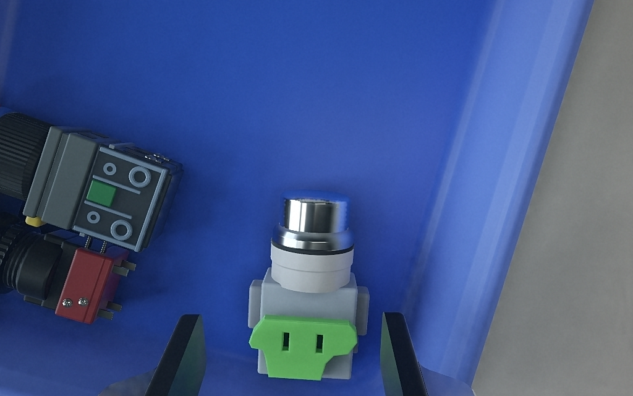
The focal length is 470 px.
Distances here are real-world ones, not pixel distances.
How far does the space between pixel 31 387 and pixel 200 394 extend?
58 mm

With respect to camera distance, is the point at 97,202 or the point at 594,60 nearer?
the point at 97,202

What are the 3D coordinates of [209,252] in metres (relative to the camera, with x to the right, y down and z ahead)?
(-0.043, 0.022, 0.190)

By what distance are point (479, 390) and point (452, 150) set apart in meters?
0.10

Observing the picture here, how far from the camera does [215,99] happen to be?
0.18 m

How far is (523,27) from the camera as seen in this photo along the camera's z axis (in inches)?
6.47

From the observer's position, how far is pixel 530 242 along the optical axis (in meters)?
0.19

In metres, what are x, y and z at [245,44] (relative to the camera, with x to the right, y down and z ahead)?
(-0.028, -0.059, 0.182)

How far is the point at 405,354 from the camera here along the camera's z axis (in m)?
0.13

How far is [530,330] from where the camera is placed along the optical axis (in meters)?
0.20

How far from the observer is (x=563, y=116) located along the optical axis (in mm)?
187

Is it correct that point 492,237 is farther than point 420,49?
No

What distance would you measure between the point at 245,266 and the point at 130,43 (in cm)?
9.8

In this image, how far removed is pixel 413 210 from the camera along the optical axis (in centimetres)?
18.8

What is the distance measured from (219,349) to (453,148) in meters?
0.12

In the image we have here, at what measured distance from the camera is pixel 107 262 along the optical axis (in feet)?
0.56

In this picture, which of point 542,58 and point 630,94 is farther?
point 630,94
